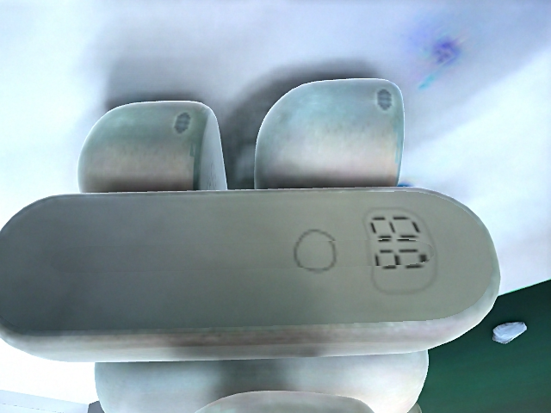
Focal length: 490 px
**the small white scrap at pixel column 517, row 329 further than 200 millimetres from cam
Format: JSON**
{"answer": true}

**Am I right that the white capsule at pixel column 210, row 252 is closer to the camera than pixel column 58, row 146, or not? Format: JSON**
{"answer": true}

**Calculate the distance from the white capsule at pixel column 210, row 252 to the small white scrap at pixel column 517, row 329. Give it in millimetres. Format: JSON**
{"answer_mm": 253}

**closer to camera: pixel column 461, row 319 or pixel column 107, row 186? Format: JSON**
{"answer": "pixel column 461, row 319"}

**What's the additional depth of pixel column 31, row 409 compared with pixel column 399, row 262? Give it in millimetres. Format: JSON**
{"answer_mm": 337}

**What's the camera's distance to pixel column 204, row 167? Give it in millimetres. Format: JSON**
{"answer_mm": 126}

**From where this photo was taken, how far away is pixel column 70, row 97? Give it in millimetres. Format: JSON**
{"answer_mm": 139}

